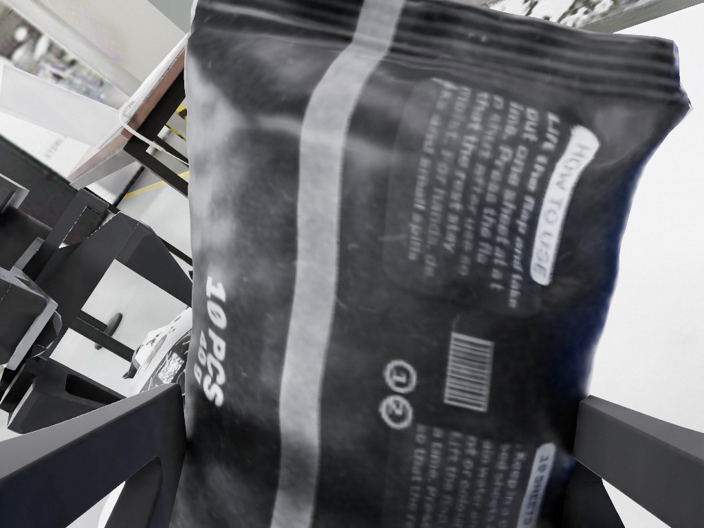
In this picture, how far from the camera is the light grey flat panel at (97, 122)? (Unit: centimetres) Close to 127.7 centimetres.
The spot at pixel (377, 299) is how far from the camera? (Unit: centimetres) Somewhere near 9.2 centimetres.
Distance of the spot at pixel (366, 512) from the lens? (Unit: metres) I'd say 0.098 metres.
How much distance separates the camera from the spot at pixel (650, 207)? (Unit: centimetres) 35.6 centimetres from the camera.
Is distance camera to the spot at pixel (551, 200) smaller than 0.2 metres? yes
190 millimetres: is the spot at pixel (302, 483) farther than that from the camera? no
